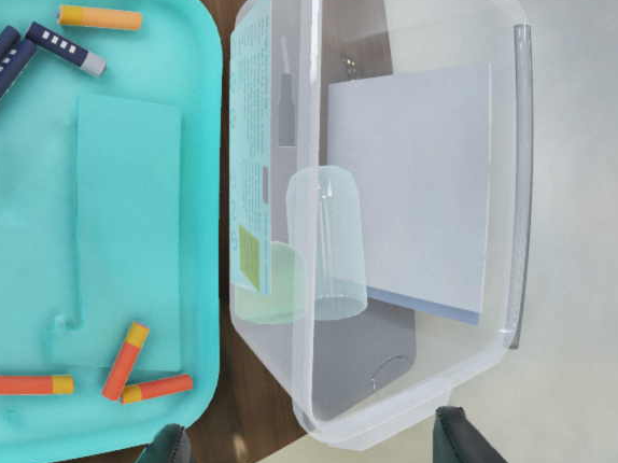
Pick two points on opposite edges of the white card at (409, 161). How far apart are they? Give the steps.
Actual span ~ 14.4 cm
Endpoints: (409, 72), (409, 307)
Span in pixels = 307 - 72 = 235 px
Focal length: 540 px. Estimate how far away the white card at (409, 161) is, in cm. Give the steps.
Distance = focal length * actual span / span in pixels = 540 * 14.4 / 235 = 33.1 cm
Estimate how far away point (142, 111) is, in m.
0.264
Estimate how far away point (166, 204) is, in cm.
27.6
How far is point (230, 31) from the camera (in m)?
0.302
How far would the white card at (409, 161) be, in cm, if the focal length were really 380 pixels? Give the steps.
Distance = focal length * actual span / span in pixels = 380 * 14.4 / 235 = 23.3 cm
